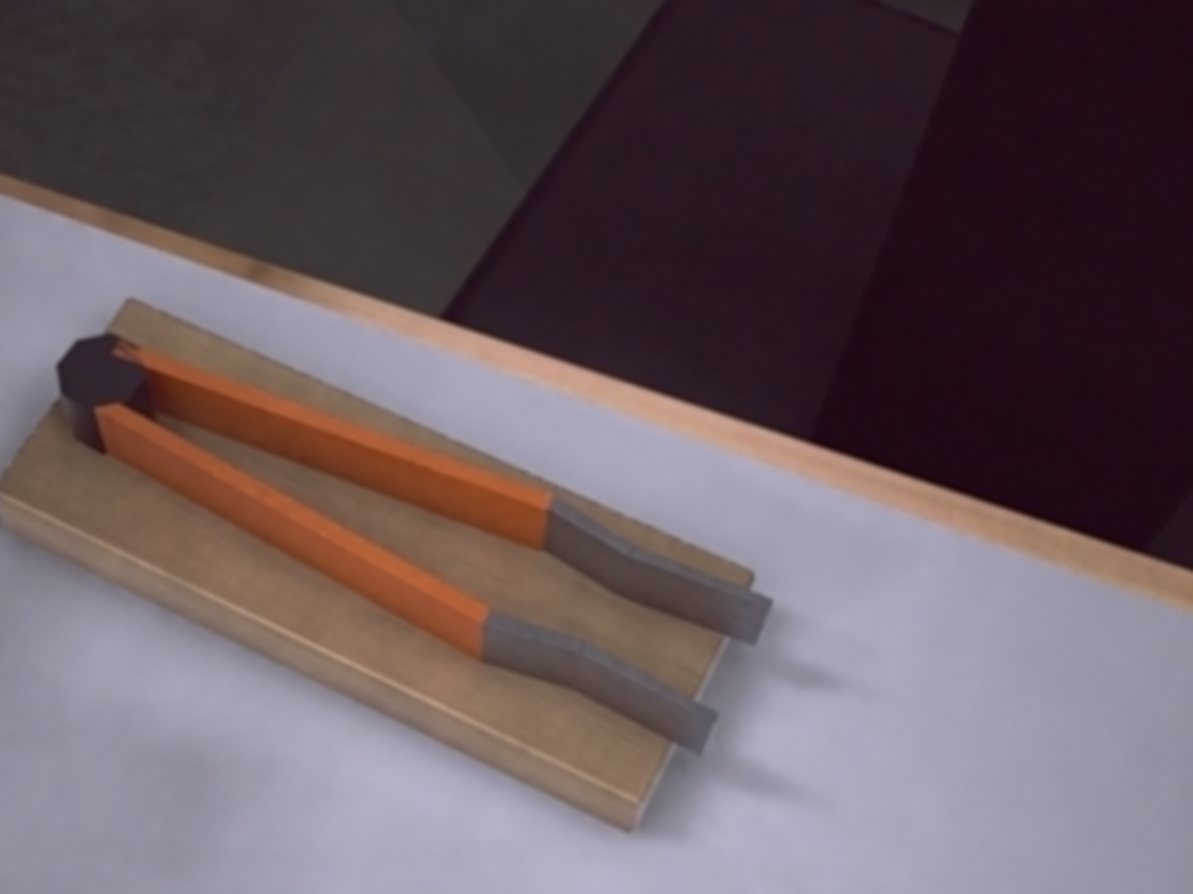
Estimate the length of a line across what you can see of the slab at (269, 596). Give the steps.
Real span ≈ 19.9 cm
Edge pixels: (18, 453), (643, 810)
Apparent span = sqrt((643 - 18)^2 + (810 - 453)^2) = 720 px
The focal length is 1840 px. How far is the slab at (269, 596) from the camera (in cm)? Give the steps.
Depth = focal length * real span / apparent span = 1840 * 19.9 / 720 = 50.9 cm
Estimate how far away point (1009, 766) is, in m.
0.49
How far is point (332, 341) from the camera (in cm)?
56.3
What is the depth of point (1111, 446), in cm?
77.0
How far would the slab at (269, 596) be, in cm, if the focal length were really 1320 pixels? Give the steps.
Depth = focal length * real span / apparent span = 1320 * 19.9 / 720 = 36.5 cm
